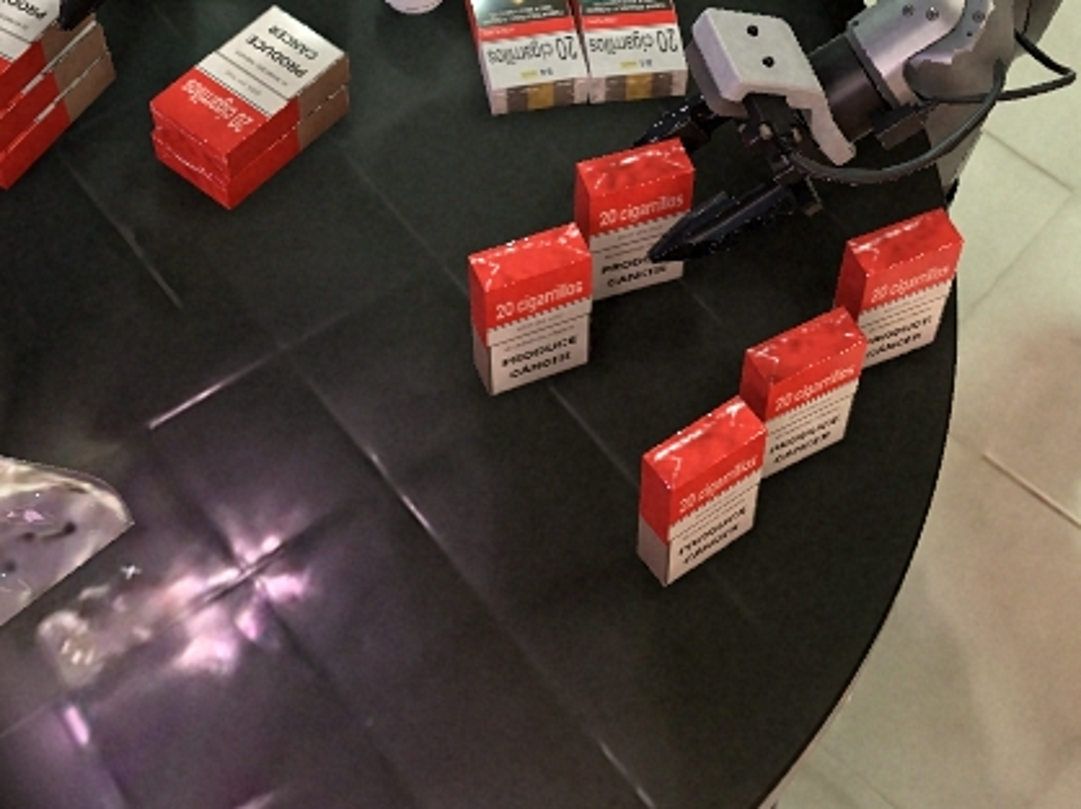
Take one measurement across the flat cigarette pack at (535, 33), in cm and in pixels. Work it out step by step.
True span ≈ 5.7 cm
Endpoints: (475, 48), (574, 24)
Span in pixels = √((574 - 475)² + (48 - 24)²) = 102 px
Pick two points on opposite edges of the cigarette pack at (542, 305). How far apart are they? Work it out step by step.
True span ≈ 6.2 cm
Endpoints: (473, 327), (591, 290)
Span in pixels = √((591 - 473)² + (327 - 290)²) = 124 px
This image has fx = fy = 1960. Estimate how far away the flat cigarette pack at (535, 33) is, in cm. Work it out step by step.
Depth = focal length · true span / span in pixels = 1960 · 5.7 / 102 = 109.5 cm
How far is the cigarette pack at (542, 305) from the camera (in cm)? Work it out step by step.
Depth = focal length · true span / span in pixels = 1960 · 6.2 / 124 = 98.0 cm
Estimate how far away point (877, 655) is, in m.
1.736
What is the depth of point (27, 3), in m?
1.028
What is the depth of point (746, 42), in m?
0.914
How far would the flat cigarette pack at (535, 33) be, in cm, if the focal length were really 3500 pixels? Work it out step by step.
Depth = focal length · true span / span in pixels = 3500 · 5.7 / 102 = 195.6 cm
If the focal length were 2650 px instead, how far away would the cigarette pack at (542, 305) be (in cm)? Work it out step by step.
Depth = focal length · true span / span in pixels = 2650 · 6.2 / 124 = 132.5 cm
